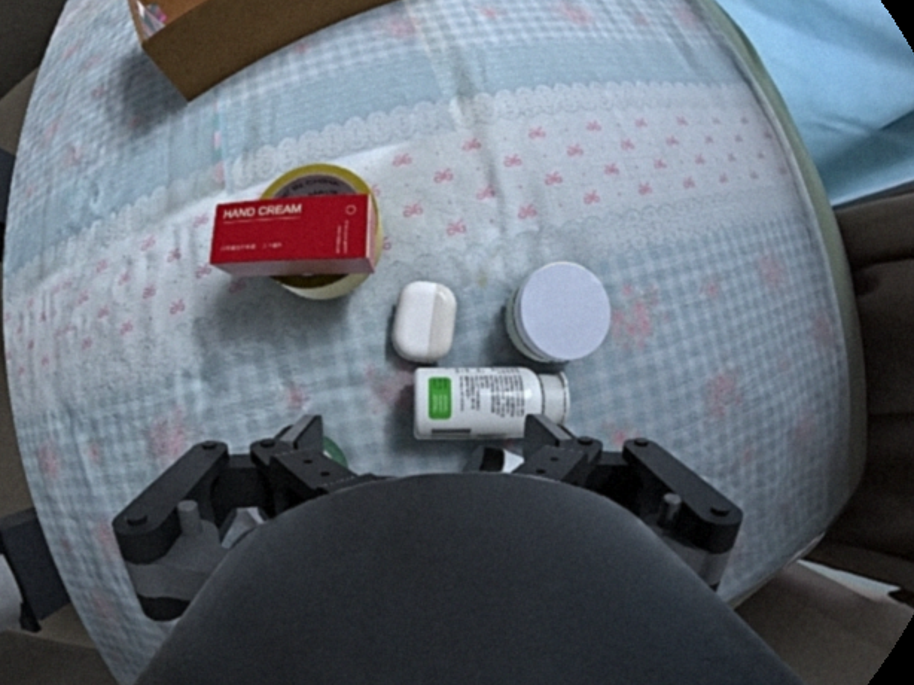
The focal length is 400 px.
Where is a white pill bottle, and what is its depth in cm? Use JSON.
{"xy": [499, 411], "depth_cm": 24.0}
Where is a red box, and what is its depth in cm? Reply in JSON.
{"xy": [299, 231], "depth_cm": 21.8}
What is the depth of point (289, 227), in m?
0.218
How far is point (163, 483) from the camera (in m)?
0.081
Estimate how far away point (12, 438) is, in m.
0.792
